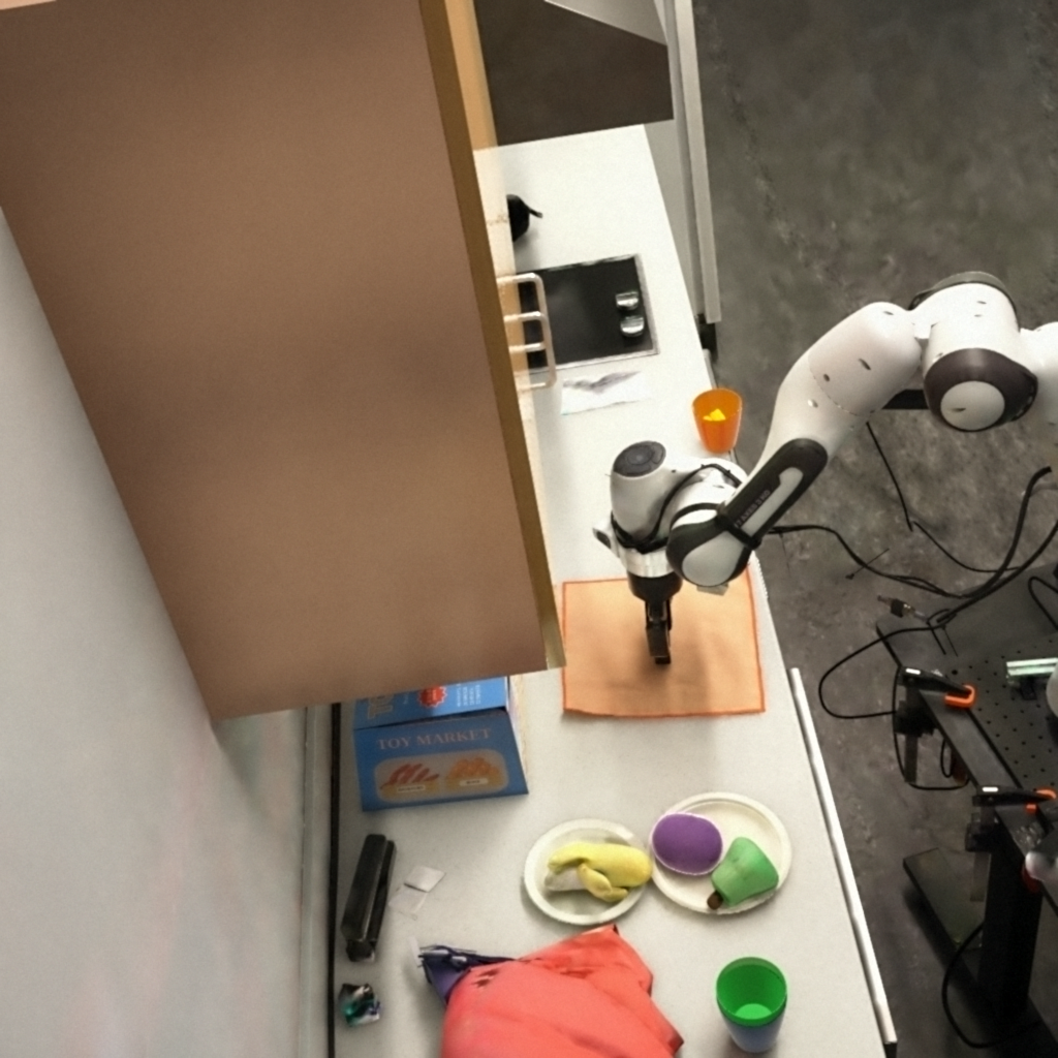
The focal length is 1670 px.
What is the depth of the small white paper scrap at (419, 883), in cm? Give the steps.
Real size ≈ 7.0 cm
Opposite edges: (400, 912), (430, 868)
Size in the image = √((430 − 400)² + (912 − 868)²) = 53 px
Depth = focal length × real size ÷ size in the image = 1670 × 7.0 ÷ 53 = 220.6 cm
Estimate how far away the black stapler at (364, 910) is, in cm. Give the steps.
Real size ≈ 16.8 cm
Opposite edges: (353, 961), (381, 833)
Size in the image = √((381 − 353)² + (961 − 833)²) = 131 px
Depth = focal length × real size ÷ size in the image = 1670 × 16.8 ÷ 131 = 214.2 cm
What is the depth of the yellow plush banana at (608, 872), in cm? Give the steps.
Real size ≈ 12.5 cm
Opposite edges: (548, 860), (648, 880)
Size in the image = √((648 − 548)² + (880 − 860)²) = 102 px
Depth = focal length × real size ÷ size in the image = 1670 × 12.5 ÷ 102 = 204.7 cm
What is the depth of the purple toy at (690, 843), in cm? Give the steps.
Real size ≈ 8.9 cm
Opposite edges: (652, 834), (723, 852)
Size in the image = √((723 − 652)² + (852 − 834)²) = 73 px
Depth = focal length × real size ÷ size in the image = 1670 × 8.9 ÷ 73 = 203.6 cm
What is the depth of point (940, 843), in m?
3.10
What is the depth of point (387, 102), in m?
1.25
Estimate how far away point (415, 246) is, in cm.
133.5
